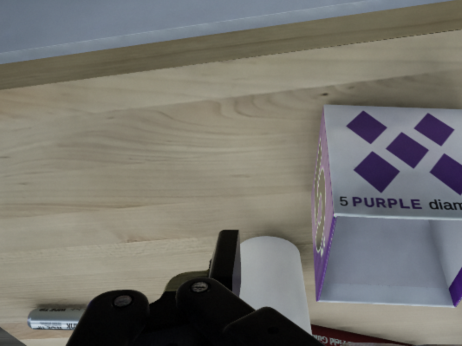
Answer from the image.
fingertips to the point at (86, 47), forward component along the approach axis only in inches?

5.3 inches

Operator check: the point at (86, 47) left or right of TCP?

left

In the eye-in-hand camera, how far vertically is the point at (86, 47) from the gripper's approach line in inches?

2.9 inches up

